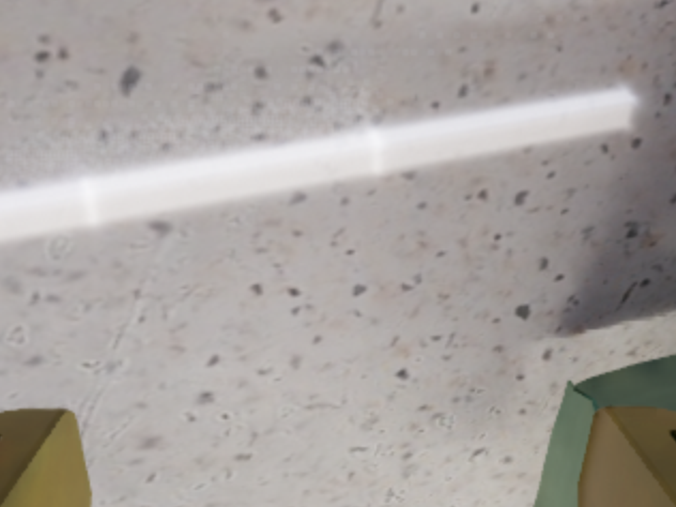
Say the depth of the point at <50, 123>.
6.5 inches
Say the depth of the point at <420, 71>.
7.1 inches
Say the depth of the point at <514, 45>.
7.3 inches
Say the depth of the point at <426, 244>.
8.0 inches
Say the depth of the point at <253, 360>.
8.1 inches
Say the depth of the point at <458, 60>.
7.2 inches
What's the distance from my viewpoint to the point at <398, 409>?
8.9 inches
